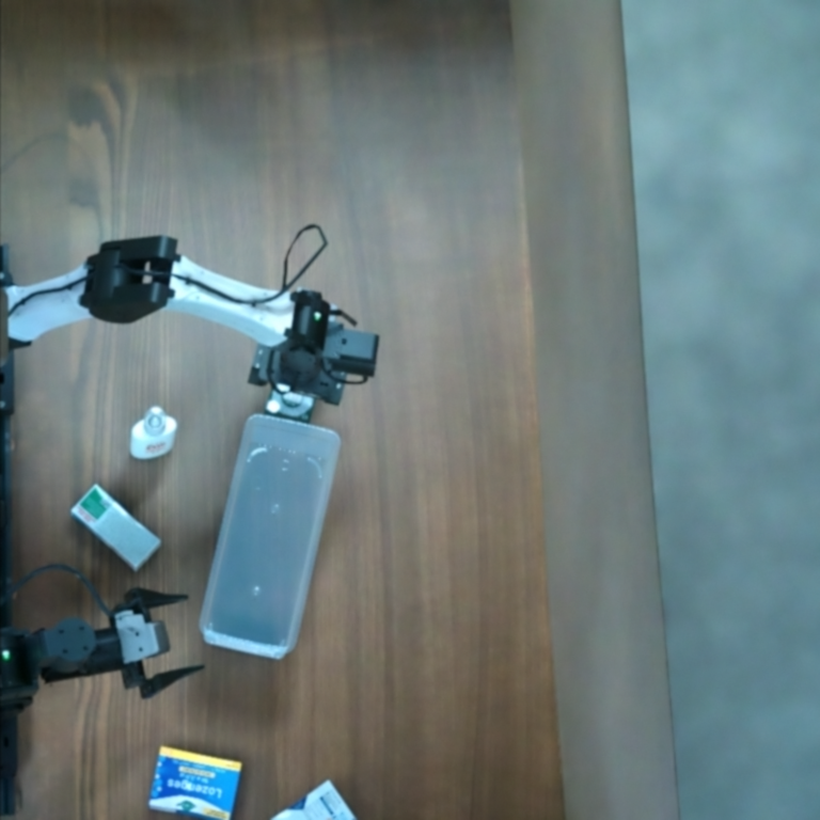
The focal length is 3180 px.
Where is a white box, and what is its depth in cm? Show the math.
Position in the image: (143, 546)
Endpoints: (82, 498), (149, 557)
Span in the image = √((149 − 82)² + (557 − 498)²) = 89 px
Physical span ≈ 12.1 cm
Distance from the camera = focal length × physical span ÷ span in the image = 3180 × 12.1 ÷ 89 = 432.3 cm
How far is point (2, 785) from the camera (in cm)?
419.3
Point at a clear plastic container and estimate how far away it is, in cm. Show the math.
Position in the image: (264, 582)
Endpoints: (243, 651), (295, 421)
Span in the image = √((295 − 243)² + (651 − 421)²) = 236 px
Physical span ≈ 32.7 cm
Distance from the camera = focal length × physical span ÷ span in the image = 3180 × 32.7 ÷ 236 = 440.6 cm
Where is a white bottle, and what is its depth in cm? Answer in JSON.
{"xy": [140, 444], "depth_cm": 429.4}
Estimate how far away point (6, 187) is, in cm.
445.3
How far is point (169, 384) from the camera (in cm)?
439.6
